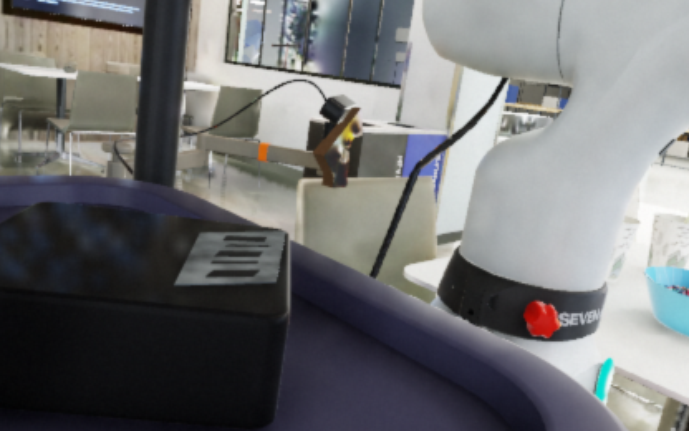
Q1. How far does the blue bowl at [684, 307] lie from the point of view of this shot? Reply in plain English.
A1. The blue bowl at [684, 307] sits about 32.7 inches away.

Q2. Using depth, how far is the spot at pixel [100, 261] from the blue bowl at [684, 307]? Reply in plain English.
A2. The distance is about 33.8 inches.

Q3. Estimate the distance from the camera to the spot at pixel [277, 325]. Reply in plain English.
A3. Depth: 6.8 inches.

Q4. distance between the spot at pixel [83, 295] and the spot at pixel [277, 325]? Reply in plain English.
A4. ~2.2 inches

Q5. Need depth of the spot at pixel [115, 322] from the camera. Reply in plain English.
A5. 6.5 inches.

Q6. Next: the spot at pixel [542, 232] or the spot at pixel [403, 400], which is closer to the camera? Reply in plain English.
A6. Should be the spot at pixel [403, 400].

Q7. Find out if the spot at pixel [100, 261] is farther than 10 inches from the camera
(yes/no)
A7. No.

